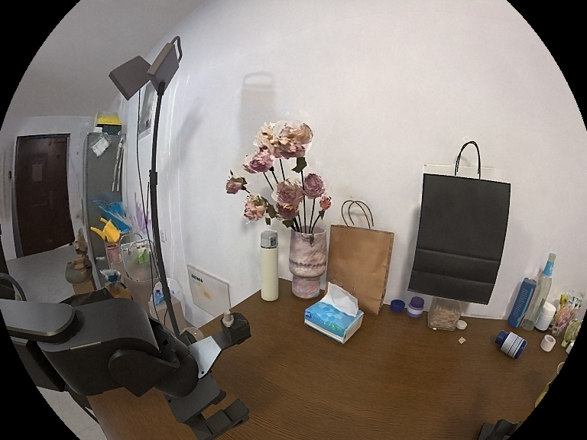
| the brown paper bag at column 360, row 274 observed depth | 64 cm |
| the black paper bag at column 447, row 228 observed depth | 44 cm |
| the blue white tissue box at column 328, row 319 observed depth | 50 cm |
